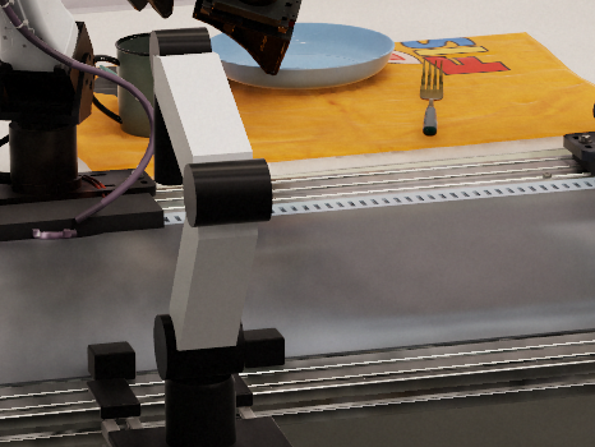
1. How far apart are the point at <120, 202> and the fork @ <436, 93> in real space, point to point?
~1.7 feet
2. what depth is the fork @ <436, 93> at
~13.0 feet
3. What's the range from the camera to the point at <68, 81>?
~11.5 feet
4. What is the distance between the camera and the point at <120, 202>?
~11.6 feet
5. How far are the point at <577, 97> and the point at <301, 356> from each other?
~2.8 feet
